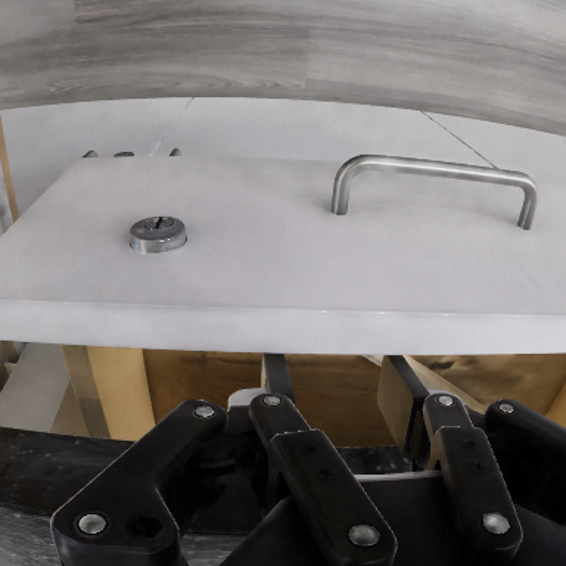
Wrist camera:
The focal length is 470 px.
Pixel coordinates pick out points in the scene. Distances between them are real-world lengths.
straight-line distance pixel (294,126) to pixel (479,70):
51.3 centimetres.
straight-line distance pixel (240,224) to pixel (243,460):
10.9 centimetres.
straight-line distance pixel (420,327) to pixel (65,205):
17.1 centimetres.
